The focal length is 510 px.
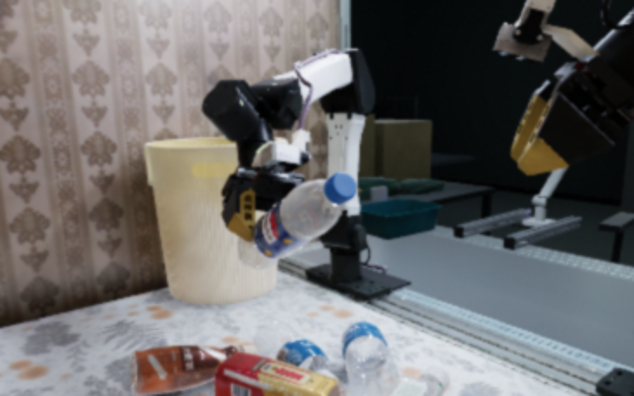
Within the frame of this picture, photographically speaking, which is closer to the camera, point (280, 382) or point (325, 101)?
point (280, 382)

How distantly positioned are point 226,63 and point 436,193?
1260 mm

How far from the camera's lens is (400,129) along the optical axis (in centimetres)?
237.0

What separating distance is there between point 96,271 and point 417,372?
2.269 feet

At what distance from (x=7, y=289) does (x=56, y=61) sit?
435 mm

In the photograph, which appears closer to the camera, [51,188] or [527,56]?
[527,56]

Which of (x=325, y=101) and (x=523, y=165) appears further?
(x=325, y=101)

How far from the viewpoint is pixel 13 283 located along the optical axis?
95.8 centimetres

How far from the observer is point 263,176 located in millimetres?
676

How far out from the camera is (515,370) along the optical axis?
2.340ft

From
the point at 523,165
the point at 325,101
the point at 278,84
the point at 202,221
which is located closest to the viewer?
the point at 523,165

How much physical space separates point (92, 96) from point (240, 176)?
0.50m

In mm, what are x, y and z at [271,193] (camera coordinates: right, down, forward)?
(-62, -6, 708)

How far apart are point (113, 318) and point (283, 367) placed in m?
0.45

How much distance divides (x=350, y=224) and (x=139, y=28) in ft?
1.90

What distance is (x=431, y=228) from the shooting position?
58.24 inches

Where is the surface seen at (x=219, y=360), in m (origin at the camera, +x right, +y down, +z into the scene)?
(-0.131, 0.219, 0.684)

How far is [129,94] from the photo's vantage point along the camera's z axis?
1050 millimetres

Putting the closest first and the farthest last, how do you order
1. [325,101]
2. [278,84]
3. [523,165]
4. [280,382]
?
[523,165] → [280,382] → [278,84] → [325,101]

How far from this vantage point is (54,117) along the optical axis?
969 mm

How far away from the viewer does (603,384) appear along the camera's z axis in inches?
25.40

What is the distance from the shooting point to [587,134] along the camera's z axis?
1.339 feet

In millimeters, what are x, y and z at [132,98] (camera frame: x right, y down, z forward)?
(-377, -203, 1056)
